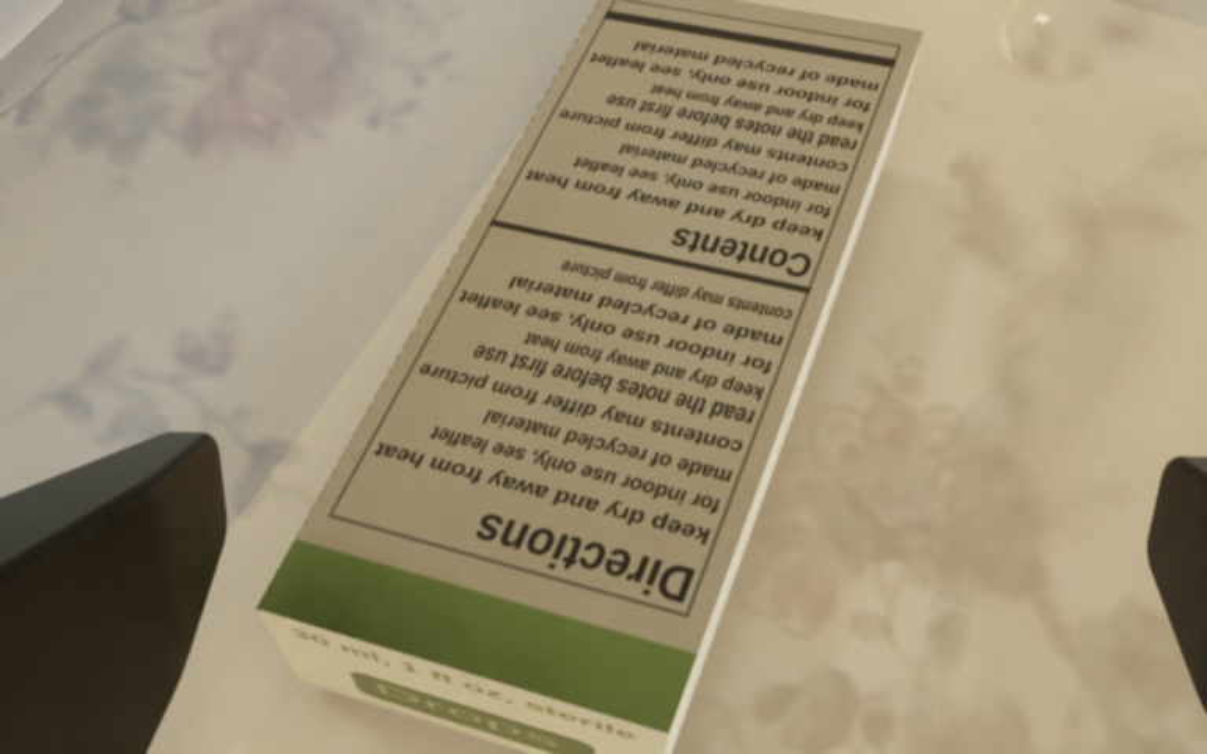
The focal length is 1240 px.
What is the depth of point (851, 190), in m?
0.154
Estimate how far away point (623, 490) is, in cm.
13.4
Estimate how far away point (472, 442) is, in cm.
13.8
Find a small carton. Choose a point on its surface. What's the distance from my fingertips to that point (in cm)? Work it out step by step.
Where the fingertips would meet: at (685, 500), depth ≈ 11.0 cm
Small carton: at (616, 314), depth ≈ 14.6 cm
Ahead = object depth − fingertip depth = 14.6 − 11.0 = 3.6 cm
Right of the fingertips ≈ -0.6 cm
Down from the fingertips ≈ -1.8 cm
Total distance = √(ahead² + right² + down²) = √(3.6² + (-0.6)² + (-1.8)²) = 4.1 cm
